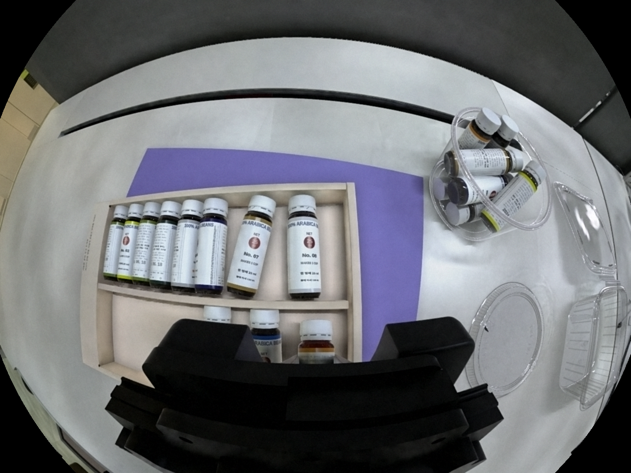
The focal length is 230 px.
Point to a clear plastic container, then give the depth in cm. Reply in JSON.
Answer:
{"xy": [575, 206], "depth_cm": 18.5}

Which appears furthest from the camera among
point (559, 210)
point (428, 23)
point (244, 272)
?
point (428, 23)

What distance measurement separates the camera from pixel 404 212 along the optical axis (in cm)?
19.8

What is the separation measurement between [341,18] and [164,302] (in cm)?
46.7

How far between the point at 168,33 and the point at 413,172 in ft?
1.713

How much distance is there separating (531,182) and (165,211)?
31.9 cm

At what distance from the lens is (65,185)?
0.736ft

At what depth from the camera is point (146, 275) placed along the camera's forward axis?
164 mm

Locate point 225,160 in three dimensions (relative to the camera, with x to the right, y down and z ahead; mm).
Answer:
(-92, -77, 215)

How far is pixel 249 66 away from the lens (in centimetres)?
26.1

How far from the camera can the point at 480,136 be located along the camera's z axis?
0.491 feet

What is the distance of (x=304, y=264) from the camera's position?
0.527ft

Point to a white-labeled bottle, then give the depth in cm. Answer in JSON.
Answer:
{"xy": [250, 259], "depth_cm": 16.3}

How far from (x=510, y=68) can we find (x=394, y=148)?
1.221 ft

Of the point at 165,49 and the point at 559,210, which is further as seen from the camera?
the point at 165,49

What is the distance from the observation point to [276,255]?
18.7 cm

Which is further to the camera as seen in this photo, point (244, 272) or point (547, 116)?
point (547, 116)

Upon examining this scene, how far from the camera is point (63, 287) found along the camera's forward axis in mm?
180

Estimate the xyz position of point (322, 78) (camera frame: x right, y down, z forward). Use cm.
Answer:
(0.9, -20.2, 24.8)
